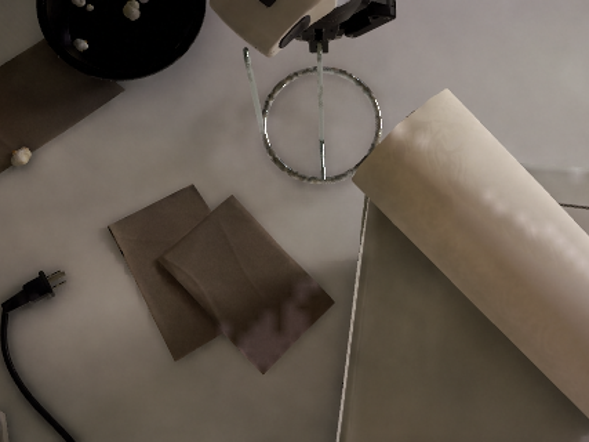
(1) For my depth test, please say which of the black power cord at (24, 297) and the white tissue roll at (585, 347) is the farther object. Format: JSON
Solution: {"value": "black power cord"}
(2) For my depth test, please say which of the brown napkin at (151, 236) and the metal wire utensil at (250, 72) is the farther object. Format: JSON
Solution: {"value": "brown napkin"}
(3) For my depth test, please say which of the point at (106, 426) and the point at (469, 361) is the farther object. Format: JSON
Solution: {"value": "point at (106, 426)"}
